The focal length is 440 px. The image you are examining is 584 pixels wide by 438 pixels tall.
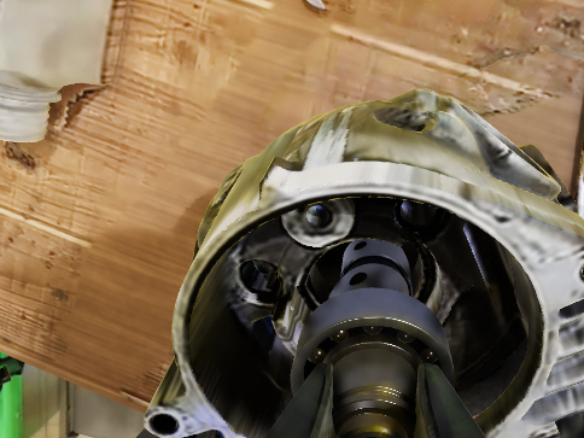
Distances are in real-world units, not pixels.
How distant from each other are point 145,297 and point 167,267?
0.092ft

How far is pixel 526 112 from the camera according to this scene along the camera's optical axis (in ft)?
0.636

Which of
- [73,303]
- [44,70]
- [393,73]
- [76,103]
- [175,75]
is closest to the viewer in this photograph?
[393,73]

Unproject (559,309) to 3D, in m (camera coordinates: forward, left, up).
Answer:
(0.094, -0.063, -0.021)

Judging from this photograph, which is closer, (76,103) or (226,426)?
(226,426)

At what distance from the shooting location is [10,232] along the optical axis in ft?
1.086

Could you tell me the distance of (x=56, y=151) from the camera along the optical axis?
0.299m

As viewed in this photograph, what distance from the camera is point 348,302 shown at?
94 mm

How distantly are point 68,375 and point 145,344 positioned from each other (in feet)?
0.246

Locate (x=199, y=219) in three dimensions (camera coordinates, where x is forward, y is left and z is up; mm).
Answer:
(278, 50, 2)

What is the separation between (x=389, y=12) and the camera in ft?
0.668

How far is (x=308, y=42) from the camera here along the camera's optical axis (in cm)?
22.3

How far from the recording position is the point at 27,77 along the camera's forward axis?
0.236 metres

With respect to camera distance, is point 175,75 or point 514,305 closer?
point 514,305

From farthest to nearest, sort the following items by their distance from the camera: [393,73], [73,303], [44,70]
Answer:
[73,303], [44,70], [393,73]

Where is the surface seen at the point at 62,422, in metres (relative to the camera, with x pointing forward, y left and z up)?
(1.119, 0.470, -0.431)

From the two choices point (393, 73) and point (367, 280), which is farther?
point (393, 73)

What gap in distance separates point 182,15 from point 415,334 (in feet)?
0.728

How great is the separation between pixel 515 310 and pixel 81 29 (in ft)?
0.787

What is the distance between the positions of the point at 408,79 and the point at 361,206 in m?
0.121

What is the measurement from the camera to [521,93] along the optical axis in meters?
0.192

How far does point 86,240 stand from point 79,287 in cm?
3.5

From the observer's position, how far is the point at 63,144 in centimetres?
29.6
